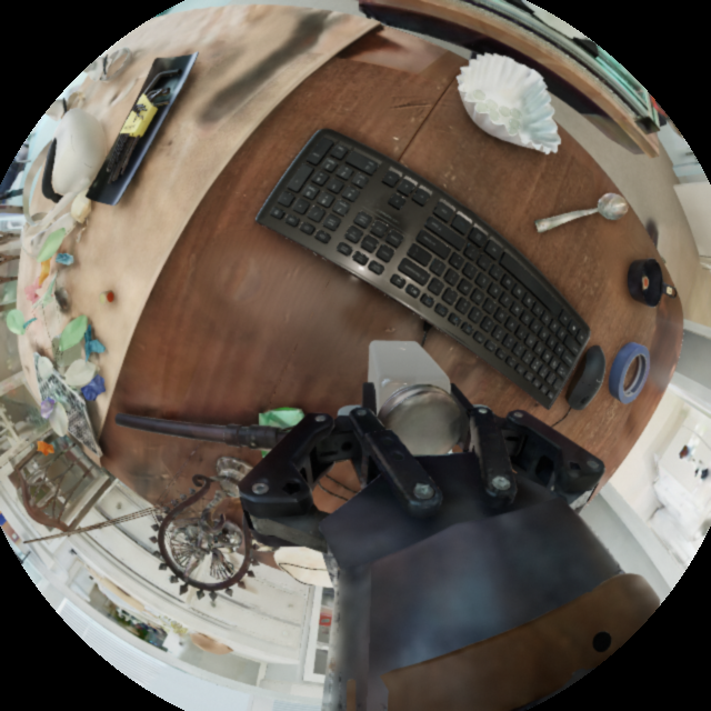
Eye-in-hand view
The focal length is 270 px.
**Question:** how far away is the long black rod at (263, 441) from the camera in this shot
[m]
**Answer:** 0.304 m

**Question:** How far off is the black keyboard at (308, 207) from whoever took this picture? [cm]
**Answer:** 25.3 cm

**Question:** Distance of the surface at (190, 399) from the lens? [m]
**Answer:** 0.349 m

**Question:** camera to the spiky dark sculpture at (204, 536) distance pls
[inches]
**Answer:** 9.6 in

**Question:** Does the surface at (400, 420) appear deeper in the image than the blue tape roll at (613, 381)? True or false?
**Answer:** false

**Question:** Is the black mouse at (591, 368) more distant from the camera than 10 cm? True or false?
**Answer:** true

